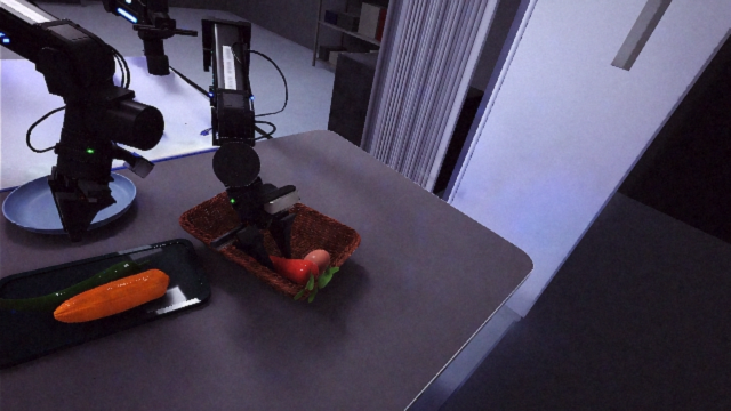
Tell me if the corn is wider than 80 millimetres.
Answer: No
